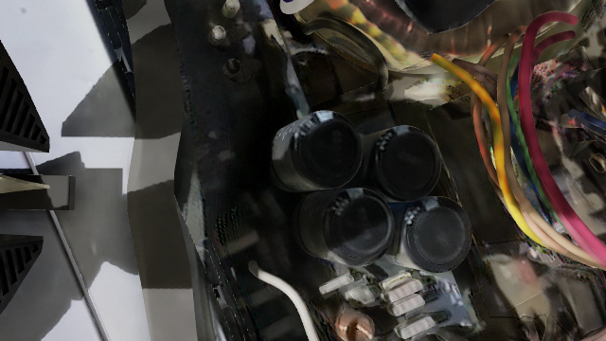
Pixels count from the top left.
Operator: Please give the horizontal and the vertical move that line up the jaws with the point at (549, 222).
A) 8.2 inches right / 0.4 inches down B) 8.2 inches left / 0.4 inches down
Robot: A)
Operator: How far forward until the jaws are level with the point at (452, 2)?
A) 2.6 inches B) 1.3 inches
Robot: A)
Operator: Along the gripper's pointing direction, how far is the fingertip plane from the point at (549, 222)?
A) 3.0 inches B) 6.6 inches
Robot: B)
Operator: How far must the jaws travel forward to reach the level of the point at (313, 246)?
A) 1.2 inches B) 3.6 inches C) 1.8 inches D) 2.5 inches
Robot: B)
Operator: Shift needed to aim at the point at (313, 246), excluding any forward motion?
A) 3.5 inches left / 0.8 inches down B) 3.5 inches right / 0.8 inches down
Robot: B)
